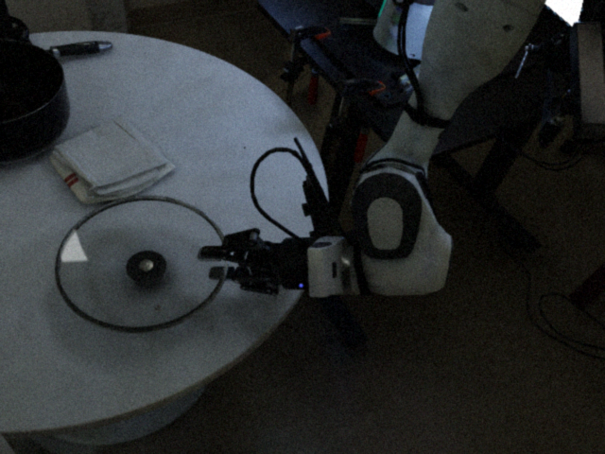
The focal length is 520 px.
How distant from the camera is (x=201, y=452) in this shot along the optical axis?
1.34m

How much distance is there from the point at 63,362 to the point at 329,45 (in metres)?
0.79

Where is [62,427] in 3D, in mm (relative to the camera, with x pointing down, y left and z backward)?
(255, 305, -655)

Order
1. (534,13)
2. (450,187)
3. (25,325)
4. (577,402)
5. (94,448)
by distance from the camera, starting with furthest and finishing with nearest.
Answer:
1. (450,187)
2. (577,402)
3. (94,448)
4. (25,325)
5. (534,13)

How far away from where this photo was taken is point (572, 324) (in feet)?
5.84

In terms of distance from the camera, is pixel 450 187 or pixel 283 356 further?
pixel 450 187

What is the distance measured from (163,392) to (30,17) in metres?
1.95

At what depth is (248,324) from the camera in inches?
30.82

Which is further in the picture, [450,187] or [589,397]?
[450,187]

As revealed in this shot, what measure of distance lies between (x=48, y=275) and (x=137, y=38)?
662 millimetres

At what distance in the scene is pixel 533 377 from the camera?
1.63 meters

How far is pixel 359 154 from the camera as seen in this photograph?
44.98 inches

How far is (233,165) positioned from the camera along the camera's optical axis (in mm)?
990

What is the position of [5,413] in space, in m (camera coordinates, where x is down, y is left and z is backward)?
(0.237, 0.378, -0.655)

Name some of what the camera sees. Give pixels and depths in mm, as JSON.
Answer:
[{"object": "white folded towel", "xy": [91, 165], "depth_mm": 904}, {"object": "glass pot lid", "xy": [148, 270], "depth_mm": 777}, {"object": "black spoon", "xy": [95, 49], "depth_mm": 1126}]

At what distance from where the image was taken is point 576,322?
5.876 feet

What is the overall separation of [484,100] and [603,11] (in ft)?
0.83

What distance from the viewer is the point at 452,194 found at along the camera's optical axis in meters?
2.10
